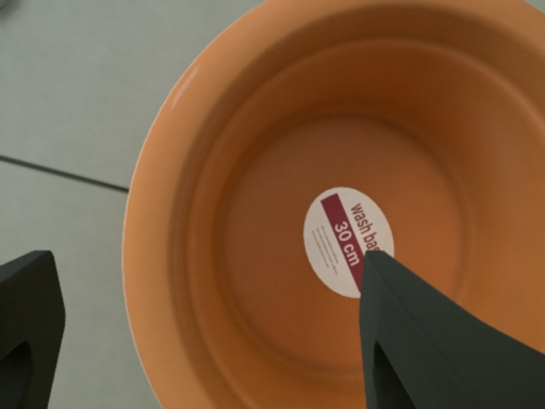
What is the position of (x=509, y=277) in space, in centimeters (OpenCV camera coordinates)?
(15.7, 4.8, 43.5)

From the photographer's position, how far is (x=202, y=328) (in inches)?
13.48

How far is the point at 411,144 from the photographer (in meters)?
0.458

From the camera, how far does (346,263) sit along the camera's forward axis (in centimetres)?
44.5

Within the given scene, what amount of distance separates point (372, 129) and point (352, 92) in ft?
0.125

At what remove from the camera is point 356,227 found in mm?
447

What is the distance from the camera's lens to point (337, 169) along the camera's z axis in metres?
0.445

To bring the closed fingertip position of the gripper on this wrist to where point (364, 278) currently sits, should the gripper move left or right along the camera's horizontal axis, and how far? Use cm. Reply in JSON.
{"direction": "right", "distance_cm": 2.4}

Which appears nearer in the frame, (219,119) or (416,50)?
(219,119)

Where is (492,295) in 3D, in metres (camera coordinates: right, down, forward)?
(0.149, 0.062, 0.442)

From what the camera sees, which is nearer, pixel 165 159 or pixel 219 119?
pixel 165 159

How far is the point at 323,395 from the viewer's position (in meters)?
0.416

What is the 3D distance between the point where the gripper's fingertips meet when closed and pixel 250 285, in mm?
330

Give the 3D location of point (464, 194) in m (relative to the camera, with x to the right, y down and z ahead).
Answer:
(0.136, -0.007, 0.462)

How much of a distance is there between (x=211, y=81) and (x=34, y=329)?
23.2 centimetres

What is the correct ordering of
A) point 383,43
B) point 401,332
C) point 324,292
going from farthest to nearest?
point 324,292 → point 383,43 → point 401,332

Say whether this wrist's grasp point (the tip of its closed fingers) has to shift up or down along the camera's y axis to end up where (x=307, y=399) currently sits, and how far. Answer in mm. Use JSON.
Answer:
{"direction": "down", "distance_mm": 108}

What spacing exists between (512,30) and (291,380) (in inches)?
9.67

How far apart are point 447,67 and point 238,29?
13.9 centimetres

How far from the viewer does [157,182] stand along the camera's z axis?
306 millimetres

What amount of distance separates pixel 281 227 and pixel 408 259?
9.4 centimetres

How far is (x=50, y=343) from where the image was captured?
10.0cm

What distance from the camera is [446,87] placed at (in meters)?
0.406

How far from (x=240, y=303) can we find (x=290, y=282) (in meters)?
0.036

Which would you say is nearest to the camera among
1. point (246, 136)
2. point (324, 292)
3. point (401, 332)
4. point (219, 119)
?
point (401, 332)

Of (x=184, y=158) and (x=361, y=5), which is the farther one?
(x=361, y=5)

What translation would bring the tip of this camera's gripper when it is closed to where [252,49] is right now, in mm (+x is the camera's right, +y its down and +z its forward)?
(0, -88, 212)
